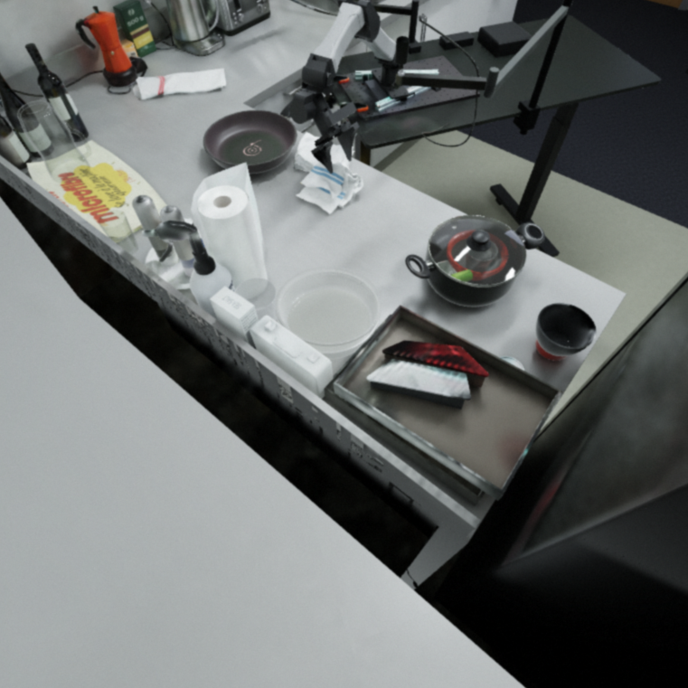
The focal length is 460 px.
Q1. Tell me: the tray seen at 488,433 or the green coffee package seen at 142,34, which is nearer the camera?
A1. tray

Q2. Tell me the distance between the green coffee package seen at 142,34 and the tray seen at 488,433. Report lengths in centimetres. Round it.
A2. 208

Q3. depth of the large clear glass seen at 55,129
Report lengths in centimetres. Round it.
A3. 138

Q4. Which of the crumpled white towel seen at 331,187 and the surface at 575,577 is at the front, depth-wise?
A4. surface at 575,577

